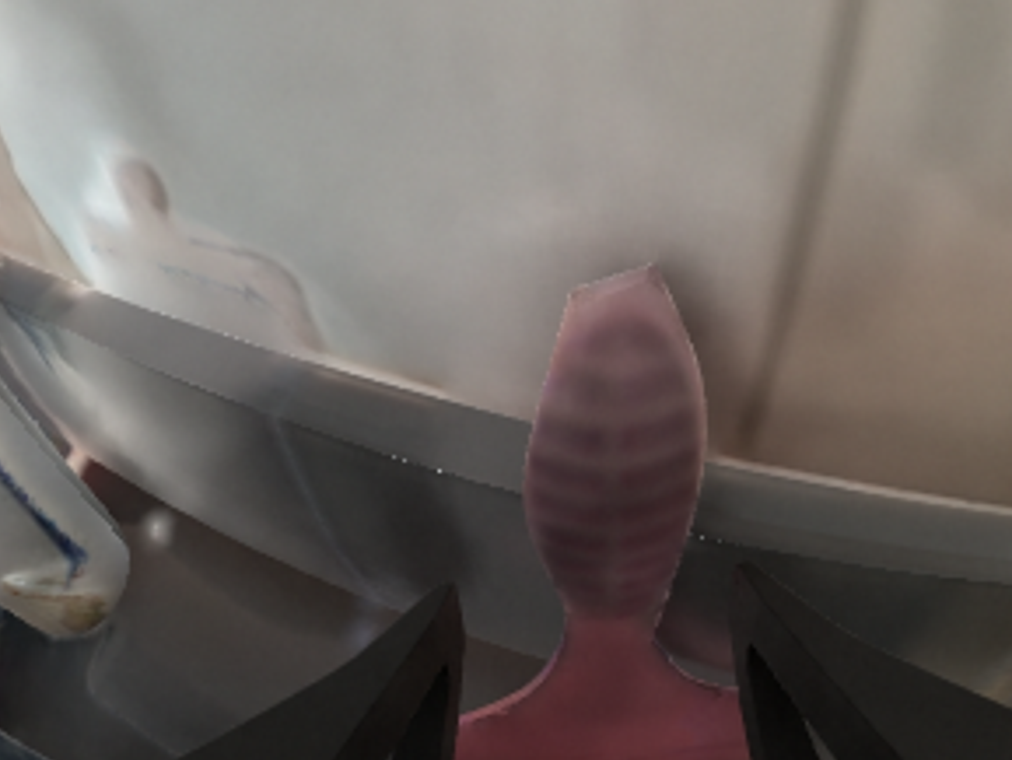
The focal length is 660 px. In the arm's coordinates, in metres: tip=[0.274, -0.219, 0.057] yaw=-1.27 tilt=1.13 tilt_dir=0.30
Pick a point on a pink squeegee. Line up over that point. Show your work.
Pink squeegee: pixel (639, 380)
Going straight down, the gripper lands at: (594, 688)
Error right in the image ~ 0.006 m
Error up in the image ~ 0.023 m
Image right, in the arm's axes = (cos(yaw), sin(yaw)) = (cos(-1.27), sin(-1.27)) = (0.296, -0.955)
Image up, in the arm's axes = (-sin(yaw), cos(yaw)) = (0.955, 0.296)
Move = error right * image right + error up * image up = 0.006 * (0.296, -0.955) + 0.023 * (0.955, 0.296) = (0.024, 0.001) m
New position = tip + move = (0.274, -0.219) + (0.024, 0.001) = (0.298, -0.218) m
Distance to move = sqrt(0.024**2 + 0.001**2) = 0.024 m
Lined up before the move (within 0.02 m)? 0.024 >= 0.02, so no
